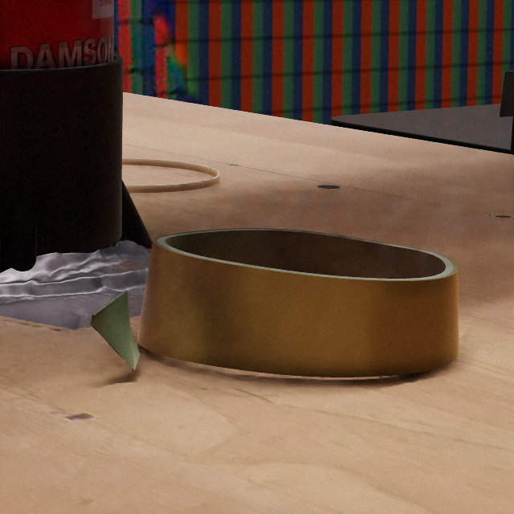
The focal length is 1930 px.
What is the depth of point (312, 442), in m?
0.436
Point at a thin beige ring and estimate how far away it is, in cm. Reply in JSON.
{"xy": [155, 189], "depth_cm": 77.8}
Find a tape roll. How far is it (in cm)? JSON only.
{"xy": [314, 291], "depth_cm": 48.2}
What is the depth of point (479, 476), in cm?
41.4
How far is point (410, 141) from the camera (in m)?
0.963
